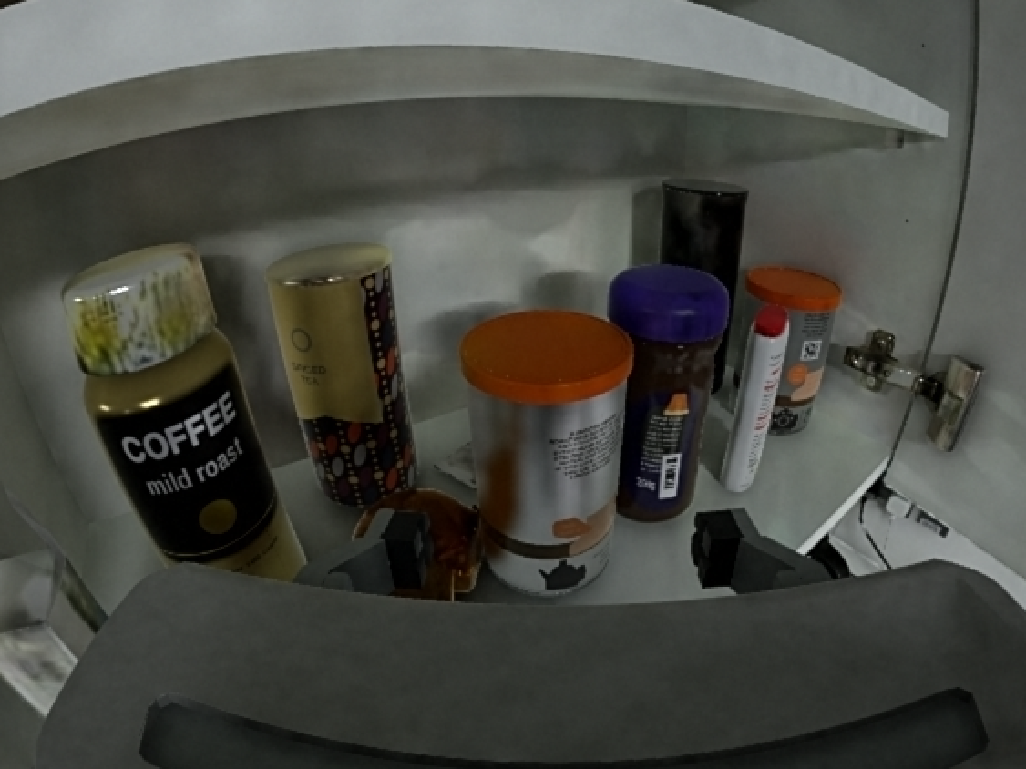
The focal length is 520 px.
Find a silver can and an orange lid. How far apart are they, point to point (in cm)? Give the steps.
Silver can: at (533, 447), depth ≈ 20.7 cm
Orange lid: at (529, 367), depth ≈ 20.6 cm
Gap in the image plane ≈ 3.3 cm
Depth gap = 20.7 - 20.6 = 0.1 cm
Distance = √(gap in the image plane² + depth gap²) = √(3.3² + 0.1²) = 3.3 cm
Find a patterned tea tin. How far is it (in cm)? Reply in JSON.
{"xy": [347, 385], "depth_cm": 27.0}
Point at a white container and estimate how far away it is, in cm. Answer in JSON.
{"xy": [757, 363], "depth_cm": 28.2}
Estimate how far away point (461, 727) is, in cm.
6.4
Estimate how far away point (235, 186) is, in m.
0.26
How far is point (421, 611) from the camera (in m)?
0.09
